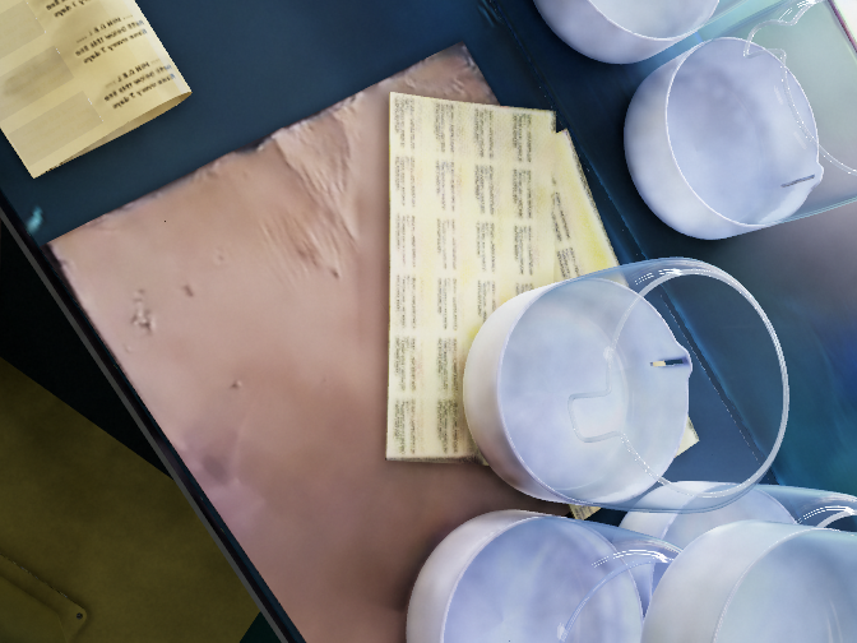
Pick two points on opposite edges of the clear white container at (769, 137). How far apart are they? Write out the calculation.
True span ~ 16.6 cm
Edges: (735, 23), (812, 214)
Span in pixels = sqrt((812 - 735)**2 + (214 - 23)**2) = 206 px
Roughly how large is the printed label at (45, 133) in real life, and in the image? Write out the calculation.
True span ~ 6.0 cm
Edges: (17, 150), (92, 106)
Span in pixels = sqrt((92 - 17)**2 + (150 - 106)**2) = 87 px
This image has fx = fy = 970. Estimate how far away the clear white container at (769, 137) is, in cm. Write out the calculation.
Depth = focal length * true span / span in pixels = 970 * 16.6 / 206 = 78.2 cm
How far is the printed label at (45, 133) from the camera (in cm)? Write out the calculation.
Depth = focal length * true span / span in pixels = 970 * 6.0 / 87 = 66.9 cm
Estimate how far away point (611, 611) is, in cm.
77.6
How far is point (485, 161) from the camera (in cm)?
81.4
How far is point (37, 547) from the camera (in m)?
1.043
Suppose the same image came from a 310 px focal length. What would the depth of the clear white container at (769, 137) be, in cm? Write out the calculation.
Depth = focal length * true span / span in pixels = 310 * 16.6 / 206 = 25.0 cm
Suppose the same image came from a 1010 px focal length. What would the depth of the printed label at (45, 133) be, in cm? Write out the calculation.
Depth = focal length * true span / span in pixels = 1010 * 6.0 / 87 = 69.7 cm
